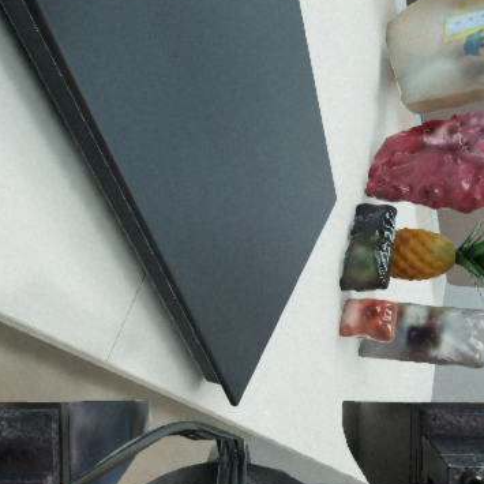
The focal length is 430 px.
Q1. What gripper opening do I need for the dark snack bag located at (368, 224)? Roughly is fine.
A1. 5 cm

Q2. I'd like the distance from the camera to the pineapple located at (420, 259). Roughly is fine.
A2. 58 cm

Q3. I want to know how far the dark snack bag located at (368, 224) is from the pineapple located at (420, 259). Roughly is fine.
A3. 10 cm

